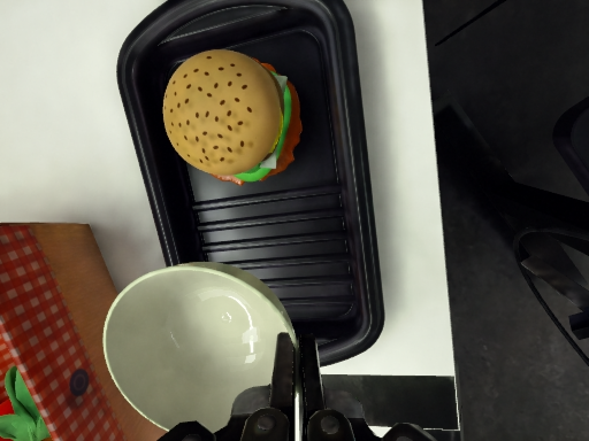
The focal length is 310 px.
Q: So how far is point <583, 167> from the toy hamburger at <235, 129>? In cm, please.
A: Approximately 21.0 cm
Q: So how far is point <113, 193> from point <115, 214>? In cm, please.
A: Approximately 1.8 cm
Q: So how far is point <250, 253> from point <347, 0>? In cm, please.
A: Approximately 18.1 cm
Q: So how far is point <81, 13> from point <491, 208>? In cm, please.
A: Approximately 100.5 cm
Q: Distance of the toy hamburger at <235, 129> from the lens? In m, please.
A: Approximately 0.152 m
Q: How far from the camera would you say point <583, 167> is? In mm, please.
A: Approximately 190 mm
